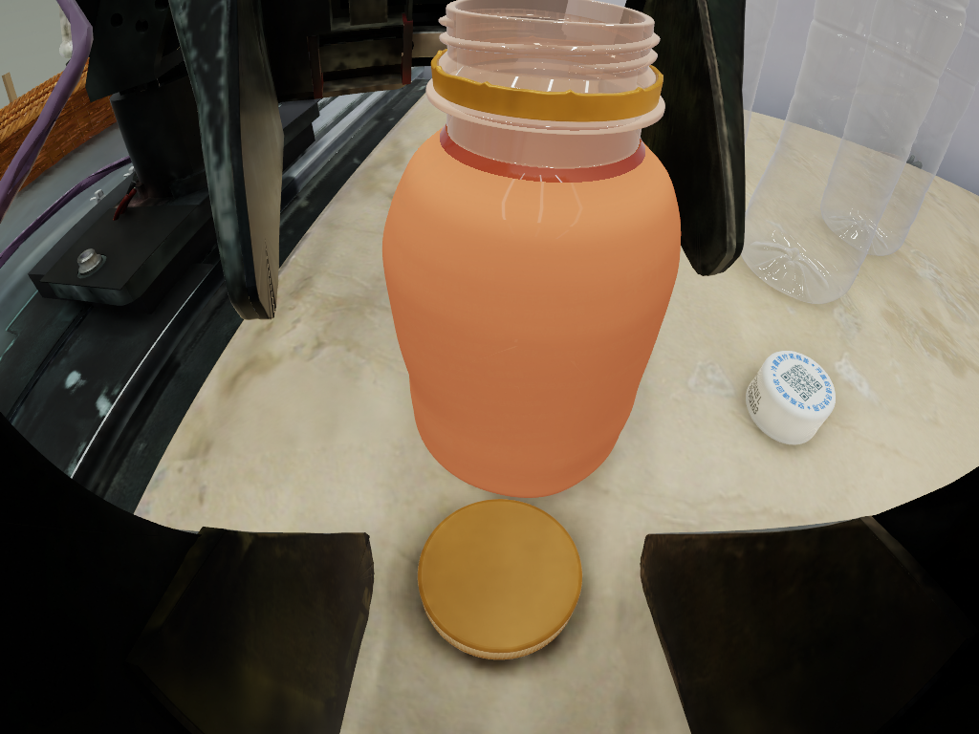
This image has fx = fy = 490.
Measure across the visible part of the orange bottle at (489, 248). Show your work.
Physical size ≈ 5.6 cm
Opposite edges: (382, 248), (680, 248)
Size in the image = 680 - 382 = 298 px
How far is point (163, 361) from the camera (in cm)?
17.8
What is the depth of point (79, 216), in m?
0.250
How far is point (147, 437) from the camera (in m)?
0.160
